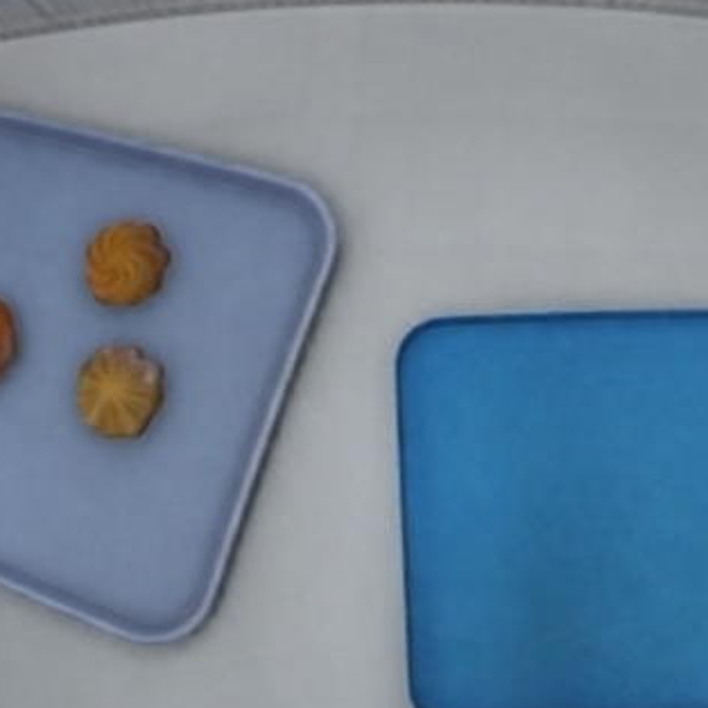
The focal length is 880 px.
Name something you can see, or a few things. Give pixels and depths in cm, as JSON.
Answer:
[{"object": "orange swirl cookie", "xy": [132, 268], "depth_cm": 40.5}, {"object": "yellow cookie", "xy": [130, 403], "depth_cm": 39.6}, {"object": "blue lid", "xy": [577, 455], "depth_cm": 37.9}]

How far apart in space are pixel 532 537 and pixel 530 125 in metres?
0.195

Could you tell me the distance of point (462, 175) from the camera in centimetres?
41.1

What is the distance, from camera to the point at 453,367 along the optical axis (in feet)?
1.291

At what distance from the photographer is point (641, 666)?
1.174ft

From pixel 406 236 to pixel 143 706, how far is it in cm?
25.1

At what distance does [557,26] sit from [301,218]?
6.36 inches

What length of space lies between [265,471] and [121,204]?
0.152 m

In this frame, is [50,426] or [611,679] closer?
[611,679]

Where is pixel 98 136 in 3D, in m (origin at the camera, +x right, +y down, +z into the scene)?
(-0.128, -0.111, 0.425)

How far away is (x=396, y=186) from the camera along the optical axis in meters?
0.414

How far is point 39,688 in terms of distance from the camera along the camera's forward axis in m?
0.391

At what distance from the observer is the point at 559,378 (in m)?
0.387

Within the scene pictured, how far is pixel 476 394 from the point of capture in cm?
39.0

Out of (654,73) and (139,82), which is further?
(139,82)

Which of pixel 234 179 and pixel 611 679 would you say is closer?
pixel 611 679

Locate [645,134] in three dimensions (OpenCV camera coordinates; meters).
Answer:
(0.138, -0.110, 0.405)

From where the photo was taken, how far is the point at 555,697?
0.360 metres
